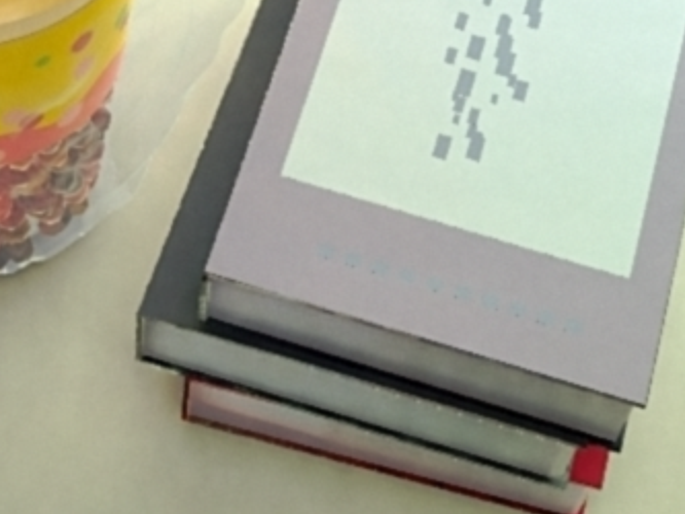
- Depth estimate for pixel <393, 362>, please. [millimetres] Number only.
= 670
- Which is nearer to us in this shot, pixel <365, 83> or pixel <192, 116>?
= pixel <365, 83>
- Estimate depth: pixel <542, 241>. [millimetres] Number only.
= 671
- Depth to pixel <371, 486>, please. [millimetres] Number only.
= 728
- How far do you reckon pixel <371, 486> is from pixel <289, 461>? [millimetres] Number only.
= 34
